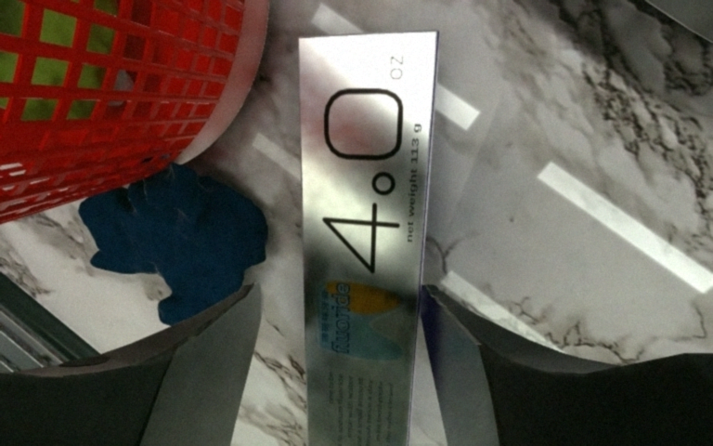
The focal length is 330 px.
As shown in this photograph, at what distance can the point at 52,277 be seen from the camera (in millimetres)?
227

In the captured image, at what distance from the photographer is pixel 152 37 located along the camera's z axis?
0.088 meters

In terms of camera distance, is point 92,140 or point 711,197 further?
point 92,140

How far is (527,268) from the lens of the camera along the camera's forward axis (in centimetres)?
15.1

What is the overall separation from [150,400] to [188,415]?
0.018 meters

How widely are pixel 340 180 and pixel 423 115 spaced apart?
3.6 centimetres

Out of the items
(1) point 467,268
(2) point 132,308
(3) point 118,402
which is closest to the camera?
(3) point 118,402

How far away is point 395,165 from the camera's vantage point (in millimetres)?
113

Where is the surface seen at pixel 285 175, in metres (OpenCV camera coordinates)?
(-0.036, -0.024, 0.167)

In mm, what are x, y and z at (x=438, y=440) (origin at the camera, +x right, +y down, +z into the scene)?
(46, 121, 185)

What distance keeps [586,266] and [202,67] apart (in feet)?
0.648

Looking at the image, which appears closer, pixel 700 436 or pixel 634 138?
pixel 700 436

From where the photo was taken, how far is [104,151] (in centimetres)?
10.1

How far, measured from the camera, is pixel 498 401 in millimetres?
74

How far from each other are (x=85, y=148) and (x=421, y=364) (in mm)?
167

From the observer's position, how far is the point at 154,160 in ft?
0.439

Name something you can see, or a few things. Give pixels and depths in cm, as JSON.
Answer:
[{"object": "long box", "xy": [343, 93], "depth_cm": 11.1}, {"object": "red basket", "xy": [206, 73], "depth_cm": 11.9}]

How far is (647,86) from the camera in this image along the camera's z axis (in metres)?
0.124
